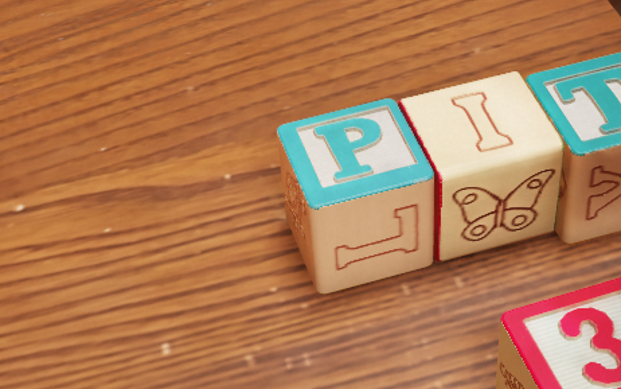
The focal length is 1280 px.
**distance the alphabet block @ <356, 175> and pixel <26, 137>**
0.109 m

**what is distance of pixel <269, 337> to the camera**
0.298 m

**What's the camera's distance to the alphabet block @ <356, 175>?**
0.291 m

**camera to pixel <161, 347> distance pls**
0.298 m

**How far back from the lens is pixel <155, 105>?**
0.360 m

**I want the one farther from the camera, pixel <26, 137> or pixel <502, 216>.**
pixel <26, 137>

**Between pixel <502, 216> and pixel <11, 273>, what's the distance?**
0.121 m

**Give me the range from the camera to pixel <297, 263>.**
0.314 m

